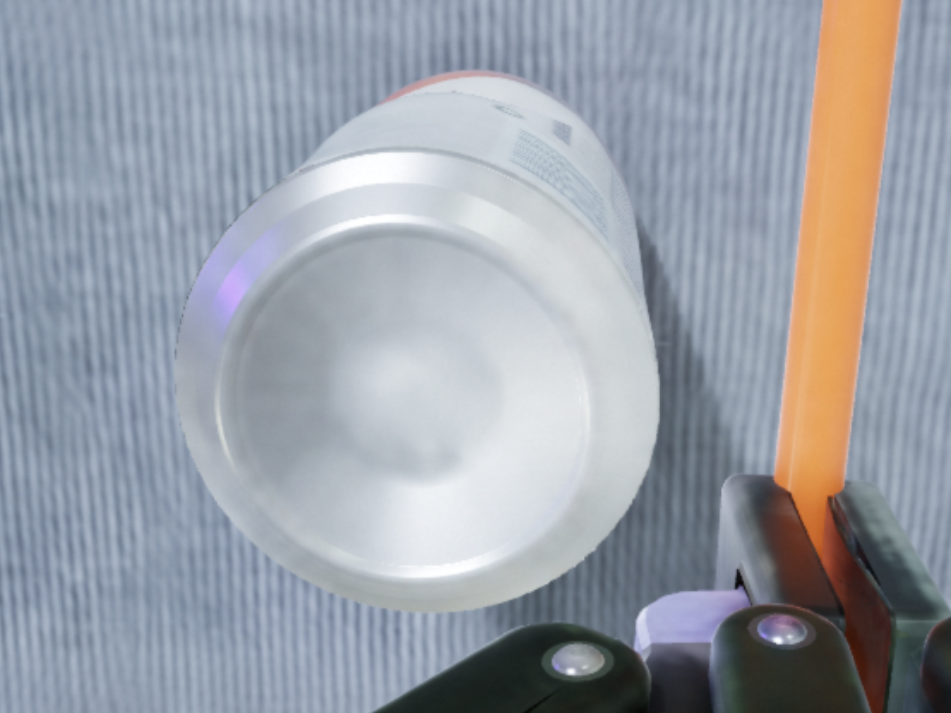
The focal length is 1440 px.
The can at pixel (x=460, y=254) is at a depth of 7 inches.
